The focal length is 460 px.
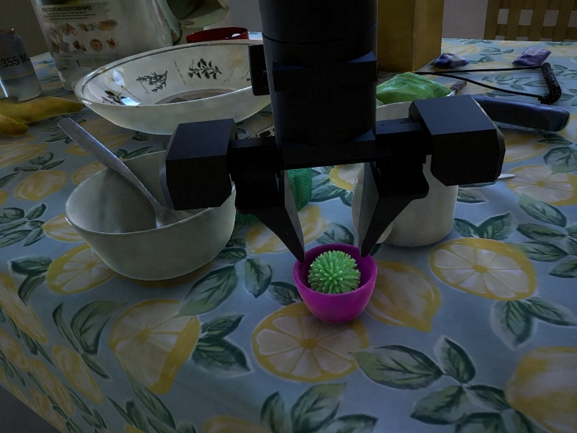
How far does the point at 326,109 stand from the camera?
8.88 inches

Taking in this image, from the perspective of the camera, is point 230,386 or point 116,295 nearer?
point 230,386

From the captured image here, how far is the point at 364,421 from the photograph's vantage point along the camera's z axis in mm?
263

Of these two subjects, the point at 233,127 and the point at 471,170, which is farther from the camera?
the point at 233,127

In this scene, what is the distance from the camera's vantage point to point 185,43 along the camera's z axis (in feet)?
3.774

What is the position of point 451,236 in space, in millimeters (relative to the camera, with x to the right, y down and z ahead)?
(140, 17, 398)

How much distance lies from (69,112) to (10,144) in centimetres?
10.9

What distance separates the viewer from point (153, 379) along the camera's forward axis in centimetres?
32.6

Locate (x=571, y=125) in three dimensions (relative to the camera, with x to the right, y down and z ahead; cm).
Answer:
(33.8, -10.8, 55.3)

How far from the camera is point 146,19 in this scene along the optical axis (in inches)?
32.11

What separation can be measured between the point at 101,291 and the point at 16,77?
675 millimetres

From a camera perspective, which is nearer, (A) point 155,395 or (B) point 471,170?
(B) point 471,170

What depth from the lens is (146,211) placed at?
1.487 feet

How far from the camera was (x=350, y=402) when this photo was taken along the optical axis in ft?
0.899

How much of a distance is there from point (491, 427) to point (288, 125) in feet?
0.645

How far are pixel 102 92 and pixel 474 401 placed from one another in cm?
66.6

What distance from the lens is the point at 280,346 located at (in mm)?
315
